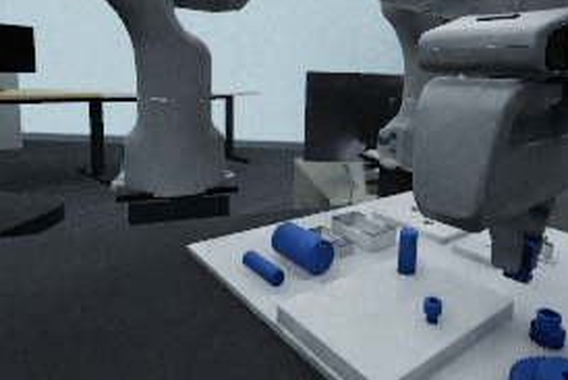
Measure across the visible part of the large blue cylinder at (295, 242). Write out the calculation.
Real span ~ 6.3 cm
Opposite edges: (275, 230), (331, 265)
Apparent span = sqrt((331 - 275)**2 + (265 - 230)**2) = 66 px
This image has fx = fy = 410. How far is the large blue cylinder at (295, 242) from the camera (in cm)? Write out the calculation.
Distance = focal length * real span / apparent span = 410 * 6.3 / 66 = 39.1 cm
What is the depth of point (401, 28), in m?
0.784
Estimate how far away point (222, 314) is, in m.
0.319
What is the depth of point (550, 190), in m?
0.250
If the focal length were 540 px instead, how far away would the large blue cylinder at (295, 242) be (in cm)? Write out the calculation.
Distance = focal length * real span / apparent span = 540 * 6.3 / 66 = 51.5 cm
